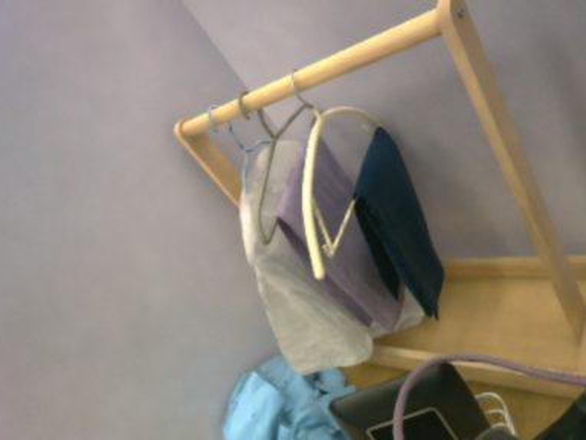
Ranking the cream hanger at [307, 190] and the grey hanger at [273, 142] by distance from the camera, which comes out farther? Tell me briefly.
Looks like the grey hanger.
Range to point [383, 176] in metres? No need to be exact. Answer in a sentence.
That's 0.70 meters.
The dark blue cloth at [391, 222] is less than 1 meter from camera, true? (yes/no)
Yes
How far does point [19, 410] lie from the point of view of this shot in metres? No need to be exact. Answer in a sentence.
It's about 0.70 meters away.
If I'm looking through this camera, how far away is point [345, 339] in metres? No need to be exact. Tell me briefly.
Depth: 0.75 meters.
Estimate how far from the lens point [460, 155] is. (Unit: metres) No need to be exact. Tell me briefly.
Maybe 0.76 meters.
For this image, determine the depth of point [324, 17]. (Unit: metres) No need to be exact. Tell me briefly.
Estimated at 0.71 meters.
